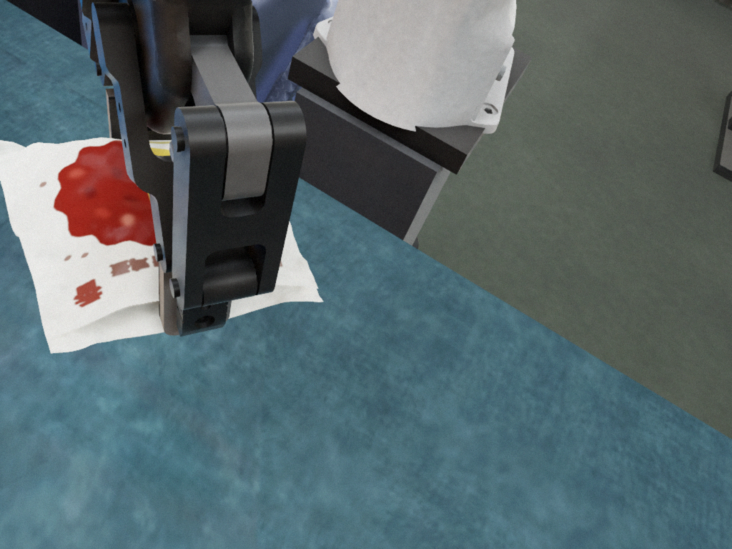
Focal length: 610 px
lens-to-point at (322, 537) distance (cm): 31.0
spatial distance the point at (319, 519) to the point at (322, 537) (cm): 0.9
range to the point at (201, 352) (cm): 35.3
measured depth of the point at (320, 78) (cm): 51.8
viewer distance to the point at (348, 86) (cm): 50.6
depth at the point at (154, 504) (cm): 29.8
depth of the point at (461, 433) (cm): 36.8
distance camera to the point at (319, 519) (cm): 31.5
